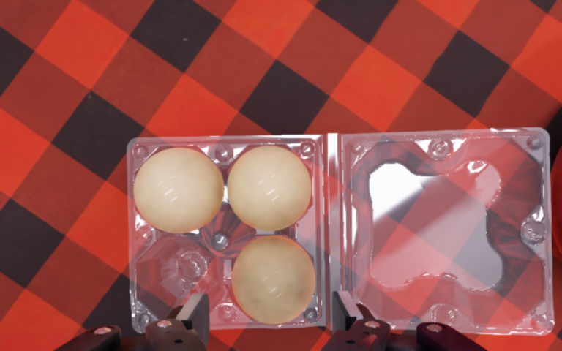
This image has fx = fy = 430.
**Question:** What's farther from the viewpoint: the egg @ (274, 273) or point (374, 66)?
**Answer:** point (374, 66)

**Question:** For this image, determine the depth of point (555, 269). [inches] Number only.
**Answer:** 10.7

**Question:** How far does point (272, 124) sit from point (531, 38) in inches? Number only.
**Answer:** 6.8

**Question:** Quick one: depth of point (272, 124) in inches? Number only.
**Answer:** 10.5

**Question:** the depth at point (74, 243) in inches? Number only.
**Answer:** 10.3

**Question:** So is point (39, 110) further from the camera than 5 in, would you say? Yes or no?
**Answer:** Yes

